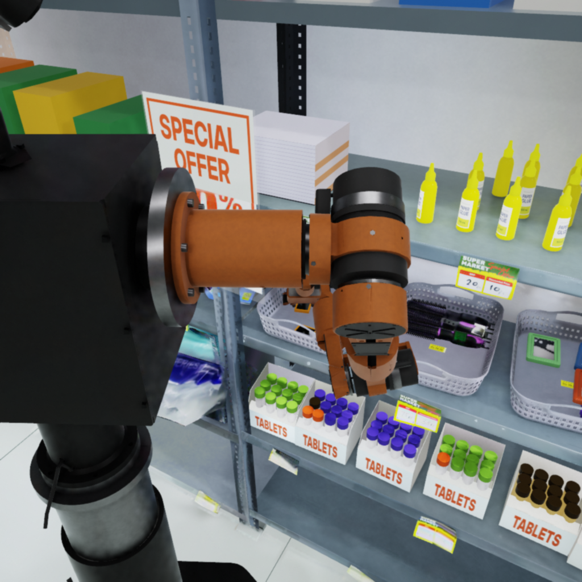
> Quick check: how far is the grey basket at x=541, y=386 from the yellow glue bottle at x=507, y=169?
About 49.4 cm
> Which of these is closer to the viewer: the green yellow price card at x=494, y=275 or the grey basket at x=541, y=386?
The green yellow price card
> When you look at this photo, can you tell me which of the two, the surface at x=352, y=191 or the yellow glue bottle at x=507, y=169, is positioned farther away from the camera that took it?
The yellow glue bottle at x=507, y=169
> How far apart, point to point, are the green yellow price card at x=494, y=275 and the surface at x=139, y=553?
About 74.1 cm
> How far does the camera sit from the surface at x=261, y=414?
About 158.1 cm
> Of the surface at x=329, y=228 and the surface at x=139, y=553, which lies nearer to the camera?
The surface at x=329, y=228
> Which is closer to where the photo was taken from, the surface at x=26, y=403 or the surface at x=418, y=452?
The surface at x=26, y=403
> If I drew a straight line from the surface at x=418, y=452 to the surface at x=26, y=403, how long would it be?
About 113.8 cm
